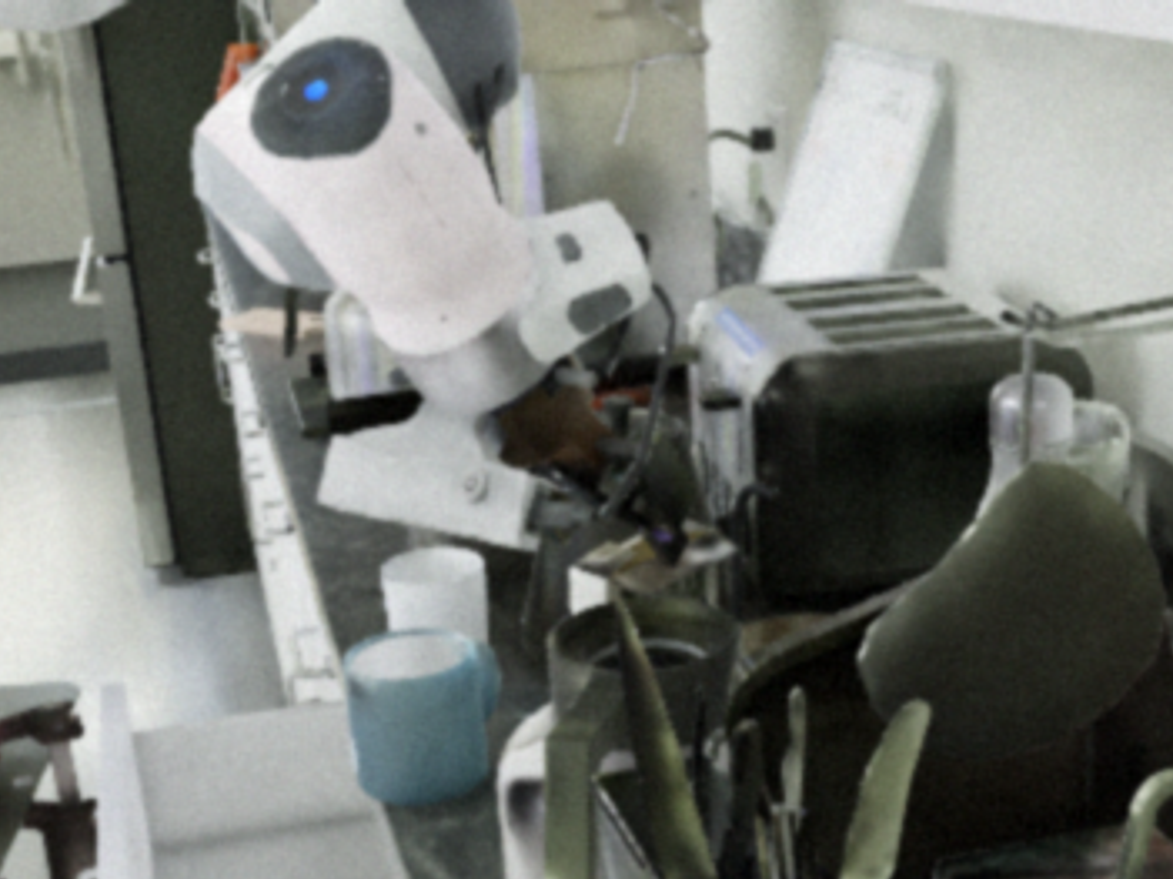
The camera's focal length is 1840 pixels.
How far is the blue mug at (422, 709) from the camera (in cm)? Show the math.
True size ≈ 11.6 cm
Edges: (422, 628), (422, 805)
Size in the image = 805 − 628 = 177 px
Distance = focal length × true size ÷ size in the image = 1840 × 11.6 ÷ 177 = 120.6 cm
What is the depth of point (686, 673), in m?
0.895
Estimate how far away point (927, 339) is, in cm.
133.4
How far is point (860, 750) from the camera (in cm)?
84.0
